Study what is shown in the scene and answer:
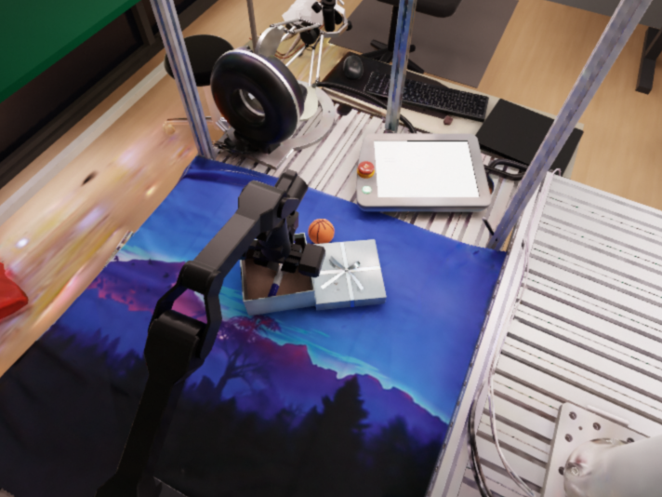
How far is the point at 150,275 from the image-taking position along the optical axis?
1.01m

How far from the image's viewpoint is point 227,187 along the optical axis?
3.763 feet

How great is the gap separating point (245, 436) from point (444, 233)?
0.64 meters

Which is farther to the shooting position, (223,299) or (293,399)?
(223,299)

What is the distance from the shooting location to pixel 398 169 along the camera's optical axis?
1.13 meters

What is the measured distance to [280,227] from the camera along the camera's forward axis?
779mm

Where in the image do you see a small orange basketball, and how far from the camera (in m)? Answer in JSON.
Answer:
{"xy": [319, 234], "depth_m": 1.013}

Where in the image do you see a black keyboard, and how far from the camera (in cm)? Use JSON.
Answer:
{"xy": [426, 93], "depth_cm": 132.7}

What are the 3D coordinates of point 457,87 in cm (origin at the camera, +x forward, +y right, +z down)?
(137.4, 38.9, -49.4)

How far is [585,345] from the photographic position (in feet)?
2.82

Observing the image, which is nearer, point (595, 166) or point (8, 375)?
point (8, 375)

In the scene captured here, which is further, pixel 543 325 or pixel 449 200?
pixel 449 200

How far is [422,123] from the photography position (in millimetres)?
1285

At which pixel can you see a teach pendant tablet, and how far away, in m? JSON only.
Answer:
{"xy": [408, 164], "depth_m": 1.140}

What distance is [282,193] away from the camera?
28.41 inches

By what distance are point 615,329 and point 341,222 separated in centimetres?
61.4

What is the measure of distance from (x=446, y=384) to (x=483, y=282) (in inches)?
10.07

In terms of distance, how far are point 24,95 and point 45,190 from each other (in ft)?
1.48

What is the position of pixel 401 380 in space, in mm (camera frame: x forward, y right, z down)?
(889, 139, 260)

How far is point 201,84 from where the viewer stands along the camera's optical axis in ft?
6.01
